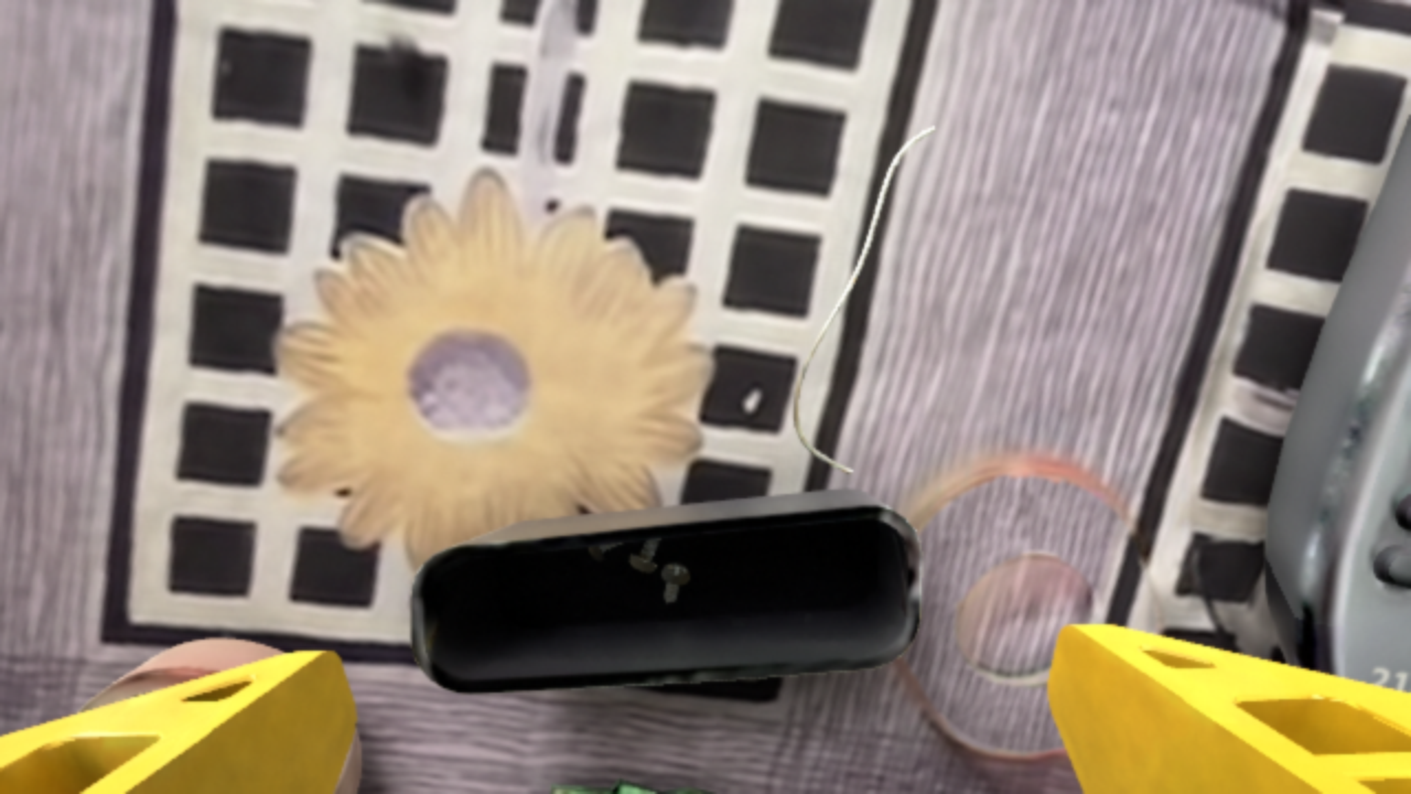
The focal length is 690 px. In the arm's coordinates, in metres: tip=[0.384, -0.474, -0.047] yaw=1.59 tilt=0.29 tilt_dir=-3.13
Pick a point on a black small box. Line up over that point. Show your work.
Black small box: pixel (785, 559)
Going straight down, the gripper lands at: (696, 571)
Gap right in the picture ~ 0.017 m
Gap up in the picture ~ 0.002 m
Picture right, in the arm's axes = (cos(yaw), sin(yaw)) = (cos(1.59), sin(1.59)) = (-0.019, 1.000)
Picture up, in the arm's axes = (-sin(yaw), cos(yaw)) = (-1.000, -0.019)
Move = gap right * picture right + gap up * picture up = 0.017 * (-0.019, 1.000) + 0.002 * (-1.000, -0.019) = (-0.002, 0.017) m
Goal = tip + move = (0.384, -0.474) + (-0.002, 0.017) = (0.382, -0.457) m
Distance to move = sqrt((-0.002)**2 + 0.017**2) = 0.017 m
Lined up before moving (within 0.02 m)? 0.017 < 0.02, so yes
